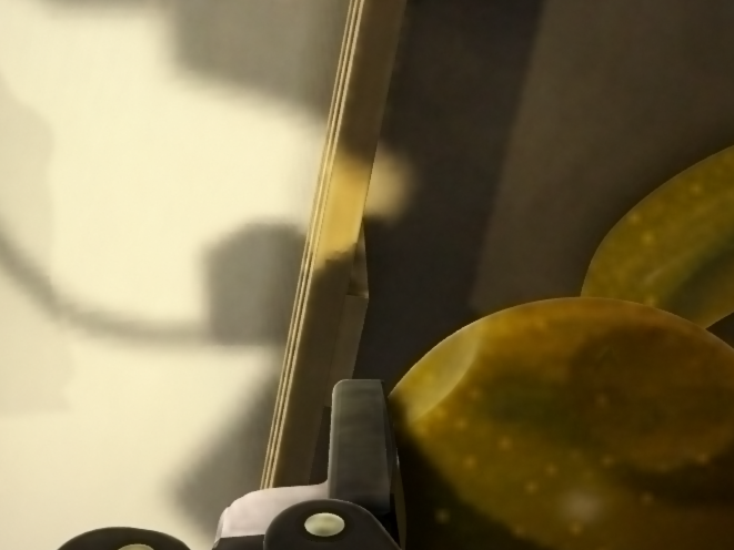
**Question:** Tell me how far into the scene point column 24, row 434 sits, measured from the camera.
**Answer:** 34.8 cm

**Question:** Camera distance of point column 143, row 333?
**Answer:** 33.5 cm

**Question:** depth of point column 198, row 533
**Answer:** 36.4 cm

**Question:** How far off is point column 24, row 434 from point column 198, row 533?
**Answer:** 6.1 cm

